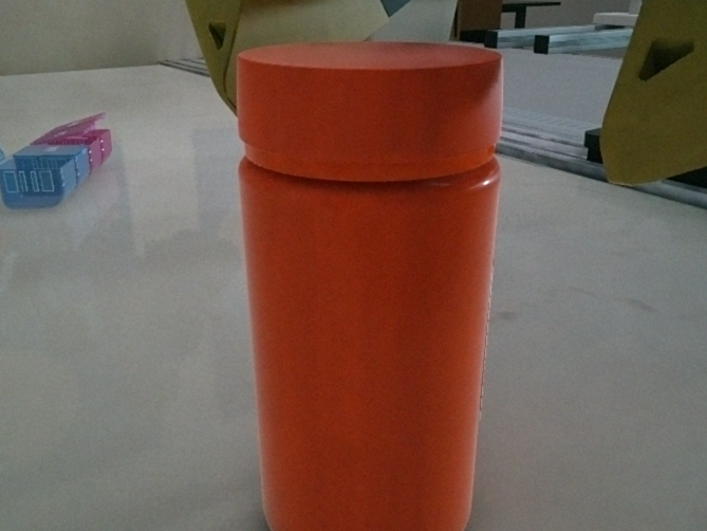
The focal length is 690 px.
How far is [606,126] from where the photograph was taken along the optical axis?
10.2 cm

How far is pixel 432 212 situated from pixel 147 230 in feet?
0.93

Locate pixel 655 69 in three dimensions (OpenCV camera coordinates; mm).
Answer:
(46, -30, 104)

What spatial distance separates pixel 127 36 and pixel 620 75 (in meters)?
1.11

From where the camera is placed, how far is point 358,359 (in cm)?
12.8

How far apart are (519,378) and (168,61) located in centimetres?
102.7

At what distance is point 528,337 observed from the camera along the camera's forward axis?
0.26 m

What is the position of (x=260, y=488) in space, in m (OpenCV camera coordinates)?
(-0.025, 0.060, 0.185)

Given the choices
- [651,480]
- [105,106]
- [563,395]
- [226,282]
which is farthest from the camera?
[105,106]

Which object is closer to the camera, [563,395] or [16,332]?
[563,395]

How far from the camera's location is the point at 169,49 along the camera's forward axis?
113.2 centimetres

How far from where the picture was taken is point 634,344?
10.10 inches

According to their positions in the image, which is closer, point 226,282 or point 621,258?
point 226,282

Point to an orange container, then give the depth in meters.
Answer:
(377, 135), 0.112 meters

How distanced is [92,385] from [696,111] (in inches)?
7.91

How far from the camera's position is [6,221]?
387 millimetres

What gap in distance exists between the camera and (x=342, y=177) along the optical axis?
0.12 metres

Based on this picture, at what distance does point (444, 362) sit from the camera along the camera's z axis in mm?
133
